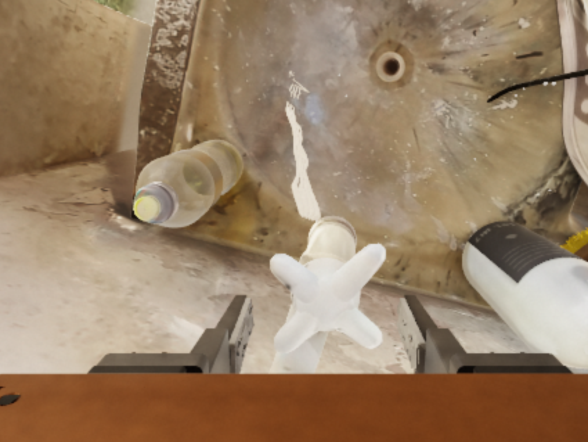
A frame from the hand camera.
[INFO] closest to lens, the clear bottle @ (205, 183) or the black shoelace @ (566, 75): the clear bottle
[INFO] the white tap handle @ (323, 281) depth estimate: 19.2 centimeters
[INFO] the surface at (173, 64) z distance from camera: 50.2 centimeters
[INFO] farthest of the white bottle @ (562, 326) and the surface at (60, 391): the white bottle @ (562, 326)
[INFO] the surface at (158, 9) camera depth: 49.2 centimeters
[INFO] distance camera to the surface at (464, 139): 64.5 centimeters
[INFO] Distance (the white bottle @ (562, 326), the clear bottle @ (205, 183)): 30.2 centimeters
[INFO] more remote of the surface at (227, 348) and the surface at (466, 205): the surface at (466, 205)
